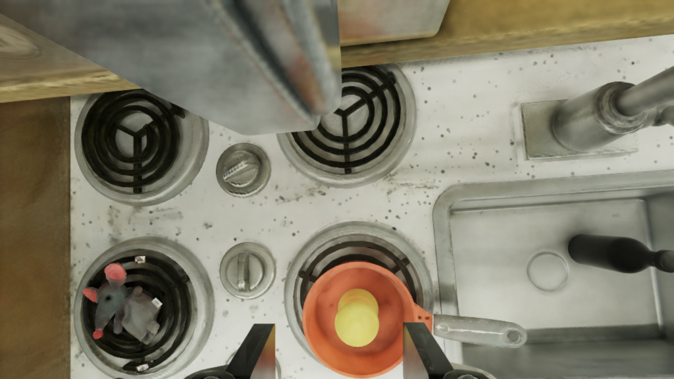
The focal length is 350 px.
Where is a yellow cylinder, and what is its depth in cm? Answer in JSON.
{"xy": [351, 327], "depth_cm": 25.3}
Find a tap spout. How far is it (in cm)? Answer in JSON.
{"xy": [626, 102], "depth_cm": 23.3}
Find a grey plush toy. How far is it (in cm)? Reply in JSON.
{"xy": [133, 319], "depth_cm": 30.7}
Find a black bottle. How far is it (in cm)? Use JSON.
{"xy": [614, 251], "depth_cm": 30.5}
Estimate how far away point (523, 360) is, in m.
0.336
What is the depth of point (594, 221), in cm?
37.3
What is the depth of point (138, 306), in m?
0.308
